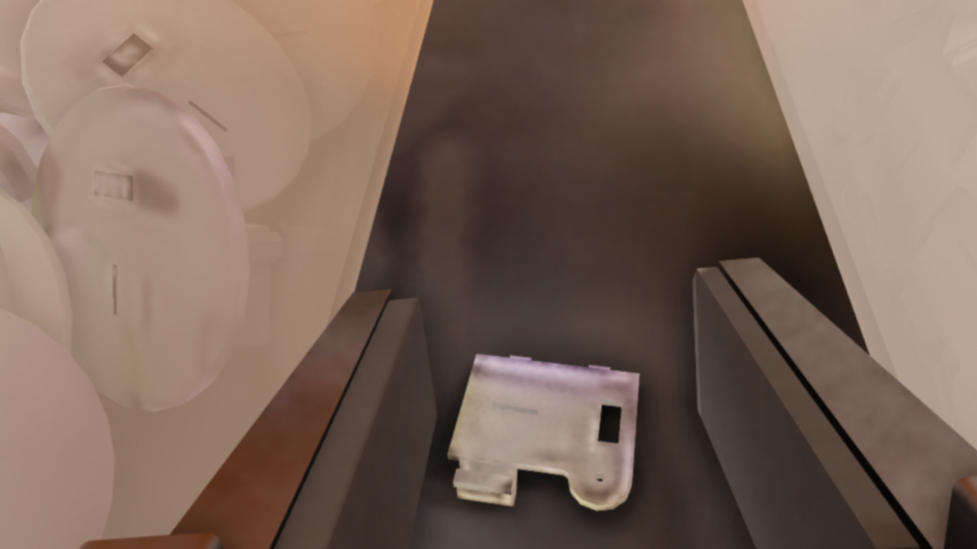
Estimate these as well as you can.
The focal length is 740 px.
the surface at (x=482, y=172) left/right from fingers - Left 0.4 inches
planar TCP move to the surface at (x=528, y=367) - Left 0.1 inches and down 0.3 inches
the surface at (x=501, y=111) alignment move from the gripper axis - Left 0.3 inches and up 0.7 inches
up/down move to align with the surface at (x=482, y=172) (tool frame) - Up 0.4 inches
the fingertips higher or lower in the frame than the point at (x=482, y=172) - Lower
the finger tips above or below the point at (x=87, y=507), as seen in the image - Above
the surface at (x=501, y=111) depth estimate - 4.7 inches
